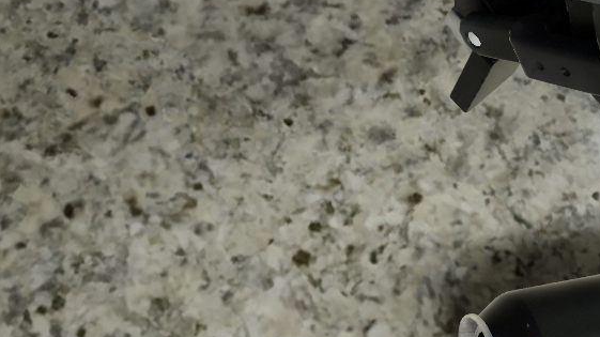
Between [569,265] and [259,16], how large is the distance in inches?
6.94

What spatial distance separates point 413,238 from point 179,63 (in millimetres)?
128

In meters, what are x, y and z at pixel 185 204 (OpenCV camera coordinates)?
(-0.048, 0.015, 0.466)

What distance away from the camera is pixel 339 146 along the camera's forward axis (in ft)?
1.58

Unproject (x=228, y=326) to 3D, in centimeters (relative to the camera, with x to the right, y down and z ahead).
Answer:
(-2.9, 6.3, 44.8)

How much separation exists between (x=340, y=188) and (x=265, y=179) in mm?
32

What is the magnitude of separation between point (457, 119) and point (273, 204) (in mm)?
92

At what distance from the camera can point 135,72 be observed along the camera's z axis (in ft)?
1.60

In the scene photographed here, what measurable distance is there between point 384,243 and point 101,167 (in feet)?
0.40

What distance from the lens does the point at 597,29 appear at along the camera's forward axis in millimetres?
202

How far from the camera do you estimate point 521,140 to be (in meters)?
0.49

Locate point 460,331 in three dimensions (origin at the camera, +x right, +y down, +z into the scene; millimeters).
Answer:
(62, 63, 429)

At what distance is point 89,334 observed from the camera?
0.44 metres

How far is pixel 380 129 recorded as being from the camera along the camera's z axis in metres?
0.49

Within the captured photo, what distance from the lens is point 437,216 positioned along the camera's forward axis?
472 mm

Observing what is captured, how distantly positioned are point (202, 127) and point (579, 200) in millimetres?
167

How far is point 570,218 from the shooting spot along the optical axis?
47.6cm

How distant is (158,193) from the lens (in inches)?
18.41
